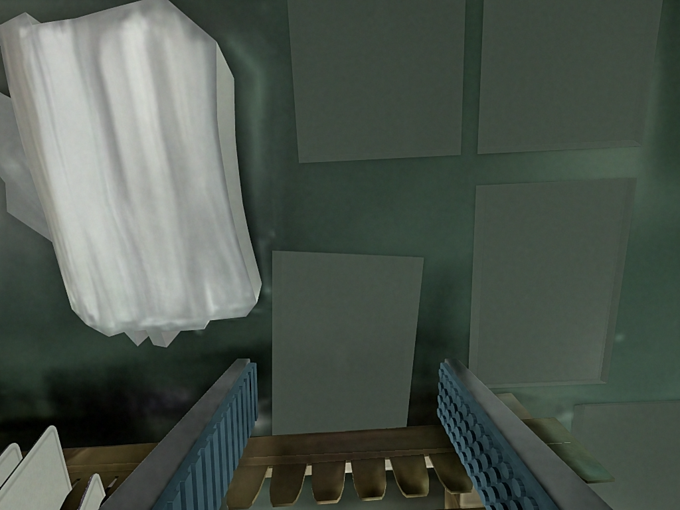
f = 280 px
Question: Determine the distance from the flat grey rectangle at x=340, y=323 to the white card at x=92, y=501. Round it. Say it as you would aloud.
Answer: Ten centimetres.

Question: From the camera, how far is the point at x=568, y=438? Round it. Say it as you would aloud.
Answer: Ten centimetres.

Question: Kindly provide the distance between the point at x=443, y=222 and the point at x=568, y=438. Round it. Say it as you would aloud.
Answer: Nine centimetres.

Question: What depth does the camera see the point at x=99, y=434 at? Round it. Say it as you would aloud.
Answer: Fourteen centimetres.

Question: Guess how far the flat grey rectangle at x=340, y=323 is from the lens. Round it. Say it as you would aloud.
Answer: Twelve centimetres.

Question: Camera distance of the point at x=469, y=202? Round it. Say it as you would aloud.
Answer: Twelve centimetres.

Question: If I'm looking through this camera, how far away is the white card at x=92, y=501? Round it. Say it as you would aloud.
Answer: Nine centimetres.

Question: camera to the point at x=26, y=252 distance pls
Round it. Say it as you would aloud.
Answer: Twelve centimetres.

